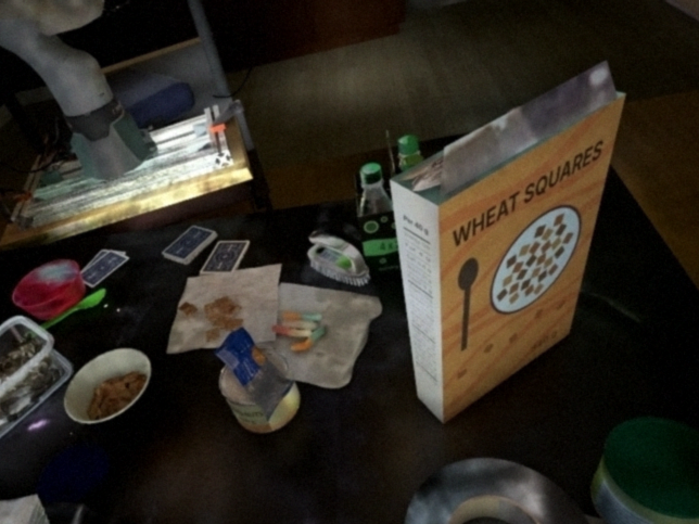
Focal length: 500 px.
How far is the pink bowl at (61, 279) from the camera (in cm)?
89.0
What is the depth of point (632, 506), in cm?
40.0
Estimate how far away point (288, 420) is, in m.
0.59
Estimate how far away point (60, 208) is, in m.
1.12
